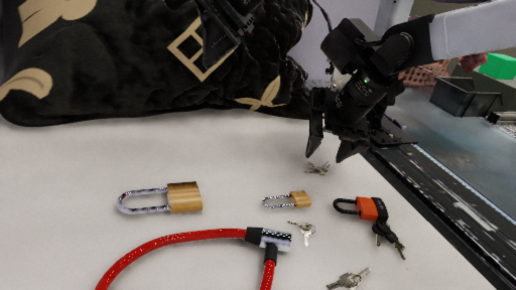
Next: the small brass padlock @ 297,198 or the dark grey parts bin @ 466,103, which is closer to the camera?
[A] the dark grey parts bin [B] the small brass padlock
Answer:
B
Could a parallel gripper set to 8 centimetres close around the orange padlock @ 371,207?
[A] No [B] Yes
Answer:
B
distance from camera to the large brass padlock @ 179,191?
[A] 49.1 centimetres [B] 24.1 centimetres
Answer:
A
Estimate how far from the lens the silver keys @ 355,280 is.
[A] 27.9 centimetres [B] 42.2 centimetres
Answer:
B
Measure the straight-line distance from the silver keys @ 355,280 to the red cable lock @ 276,241.
[A] 11.1 centimetres [B] 5.4 centimetres [C] 3.7 centimetres [D] 7.7 centimetres
Answer:
A
Estimate, in the real 3D scene, the distance from the small brass padlock @ 297,198 to the large brass padlock @ 179,191.
[A] 8.5 centimetres [B] 18.3 centimetres
Answer:
B
